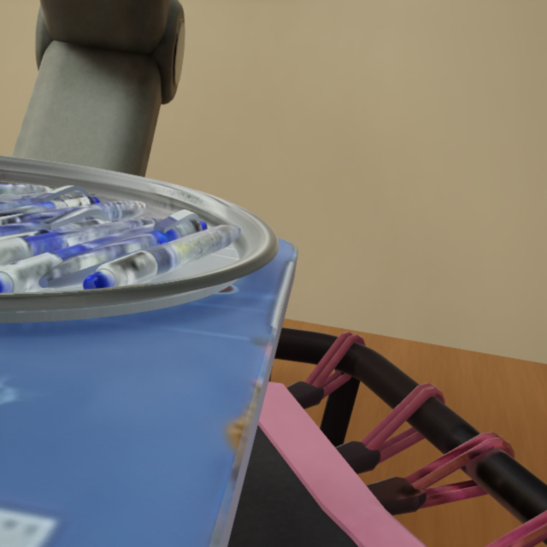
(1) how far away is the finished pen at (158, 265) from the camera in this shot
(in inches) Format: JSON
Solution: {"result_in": 10.9}
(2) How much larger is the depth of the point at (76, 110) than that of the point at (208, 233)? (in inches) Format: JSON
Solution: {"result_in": 30.8}
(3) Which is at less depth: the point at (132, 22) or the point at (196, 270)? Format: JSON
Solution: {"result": "point at (196, 270)"}
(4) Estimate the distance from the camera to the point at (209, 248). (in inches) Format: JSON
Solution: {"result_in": 12.6}
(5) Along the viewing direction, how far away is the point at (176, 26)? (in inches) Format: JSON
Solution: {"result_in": 47.0}
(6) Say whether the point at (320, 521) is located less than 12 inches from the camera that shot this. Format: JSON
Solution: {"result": false}
